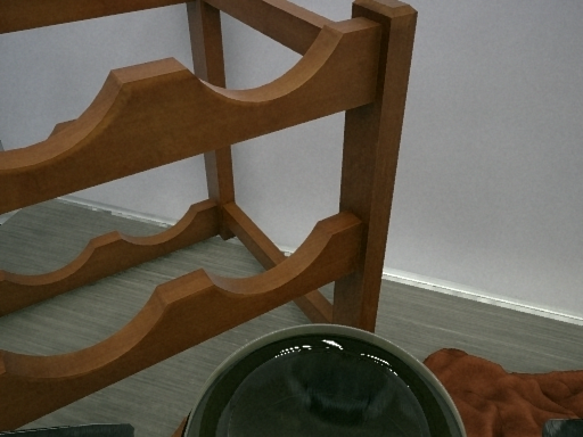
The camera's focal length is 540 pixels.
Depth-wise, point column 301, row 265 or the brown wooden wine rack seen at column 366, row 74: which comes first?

the brown wooden wine rack seen at column 366, row 74

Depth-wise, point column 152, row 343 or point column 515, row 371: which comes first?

point column 152, row 343

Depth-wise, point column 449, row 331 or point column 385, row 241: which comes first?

point column 385, row 241

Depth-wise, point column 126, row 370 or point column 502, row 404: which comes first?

point column 126, row 370

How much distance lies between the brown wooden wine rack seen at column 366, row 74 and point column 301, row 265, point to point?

0.110 m

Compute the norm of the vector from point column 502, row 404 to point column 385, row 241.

0.153 m

